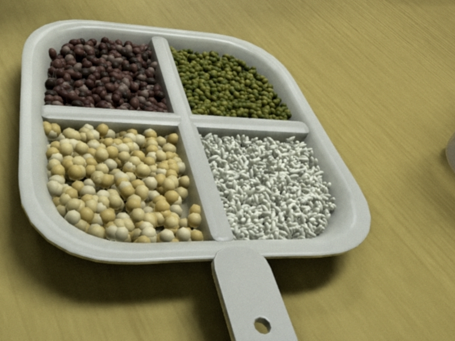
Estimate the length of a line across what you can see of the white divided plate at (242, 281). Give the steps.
True size ~ 17.2 cm
Opposite edges: (21, 74), (351, 250)
Size in pixels = sqrt((351 - 21)**2 + (250 - 74)**2) = 374 px
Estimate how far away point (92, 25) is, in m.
0.33
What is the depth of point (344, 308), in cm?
24.8
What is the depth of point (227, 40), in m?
0.35
